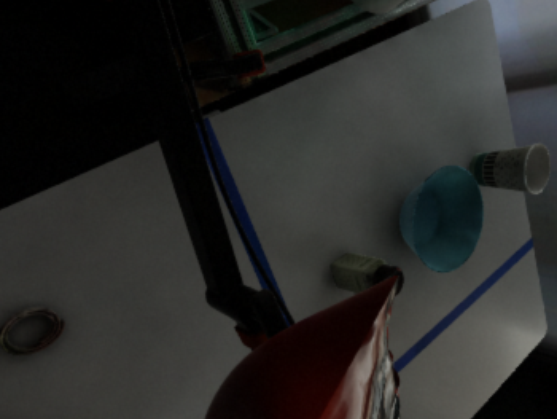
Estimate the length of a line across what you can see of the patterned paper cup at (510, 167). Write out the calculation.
Actual size ≈ 7.0 cm
Edges: (510, 148), (510, 189)
Size in the image = 189 − 148 = 41 px
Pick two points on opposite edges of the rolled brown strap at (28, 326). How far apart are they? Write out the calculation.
Actual size ≈ 4.6 cm
Edges: (21, 310), (40, 350)
Size in the image = √((40 − 21)² + (350 − 310)²) = 44 px
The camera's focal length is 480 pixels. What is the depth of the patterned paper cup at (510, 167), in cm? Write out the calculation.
Distance = focal length × actual size ÷ size in the image = 480 × 7.0 ÷ 41 = 82.0 cm
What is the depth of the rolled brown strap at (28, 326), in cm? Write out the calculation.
Distance = focal length × actual size ÷ size in the image = 480 × 4.6 ÷ 44 = 50.2 cm
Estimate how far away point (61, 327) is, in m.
0.504
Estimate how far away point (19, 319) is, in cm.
48.0
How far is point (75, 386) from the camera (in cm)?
53.1
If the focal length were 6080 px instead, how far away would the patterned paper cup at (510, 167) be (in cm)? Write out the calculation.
Distance = focal length × actual size ÷ size in the image = 6080 × 7.0 ÷ 41 = 1038.0 cm
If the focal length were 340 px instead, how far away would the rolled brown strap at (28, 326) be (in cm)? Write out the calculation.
Distance = focal length × actual size ÷ size in the image = 340 × 4.6 ÷ 44 = 35.5 cm
